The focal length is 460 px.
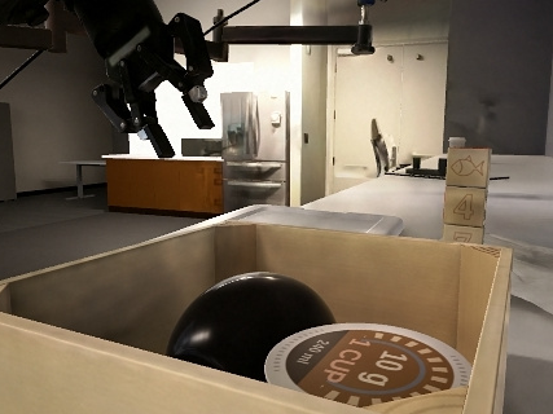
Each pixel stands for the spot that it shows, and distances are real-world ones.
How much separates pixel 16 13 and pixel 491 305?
0.46m

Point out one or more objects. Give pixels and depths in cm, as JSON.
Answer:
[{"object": "wooden toy block", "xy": [461, 198], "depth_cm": 34.6}, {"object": "wooden letter block", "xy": [466, 170], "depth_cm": 34.1}]

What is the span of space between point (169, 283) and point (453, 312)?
0.383ft

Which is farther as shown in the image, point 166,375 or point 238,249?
point 238,249

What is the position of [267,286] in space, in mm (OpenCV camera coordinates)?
(-3, 25, 143)

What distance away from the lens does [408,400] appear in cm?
7.2

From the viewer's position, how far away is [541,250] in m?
0.39

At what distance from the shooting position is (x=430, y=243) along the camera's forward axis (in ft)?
0.60

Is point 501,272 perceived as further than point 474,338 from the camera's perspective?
No

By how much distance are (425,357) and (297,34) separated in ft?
2.11

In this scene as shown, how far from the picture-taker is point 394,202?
758 mm

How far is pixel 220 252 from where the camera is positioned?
0.22 metres

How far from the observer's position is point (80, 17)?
0.46 metres

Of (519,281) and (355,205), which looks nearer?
(519,281)

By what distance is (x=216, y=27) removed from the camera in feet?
2.35

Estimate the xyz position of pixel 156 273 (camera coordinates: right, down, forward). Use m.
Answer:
(-0.047, 0.026, 0.185)

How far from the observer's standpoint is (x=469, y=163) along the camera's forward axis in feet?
1.12

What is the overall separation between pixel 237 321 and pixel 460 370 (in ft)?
0.20
